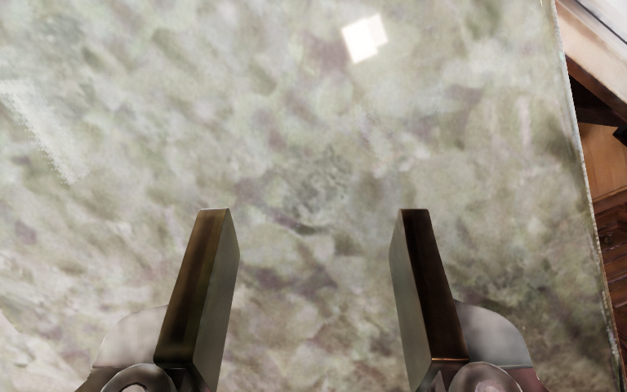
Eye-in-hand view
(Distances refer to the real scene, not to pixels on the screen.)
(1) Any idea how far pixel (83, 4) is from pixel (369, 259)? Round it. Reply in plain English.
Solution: They're about 18 cm apart.
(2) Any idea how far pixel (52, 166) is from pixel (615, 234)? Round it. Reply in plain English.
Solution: They're about 126 cm apart.
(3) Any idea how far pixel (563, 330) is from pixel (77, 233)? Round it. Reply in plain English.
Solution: They're about 28 cm apart.
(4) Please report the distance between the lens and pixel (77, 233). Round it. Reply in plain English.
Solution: It's 18 cm away.
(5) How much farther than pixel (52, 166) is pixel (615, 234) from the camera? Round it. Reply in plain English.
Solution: My estimate is 83 cm.
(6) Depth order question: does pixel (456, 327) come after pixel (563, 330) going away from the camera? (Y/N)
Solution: N
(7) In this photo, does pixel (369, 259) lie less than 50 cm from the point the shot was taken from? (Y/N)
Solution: Y
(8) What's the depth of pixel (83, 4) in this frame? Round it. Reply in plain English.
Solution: 16 cm from the camera.
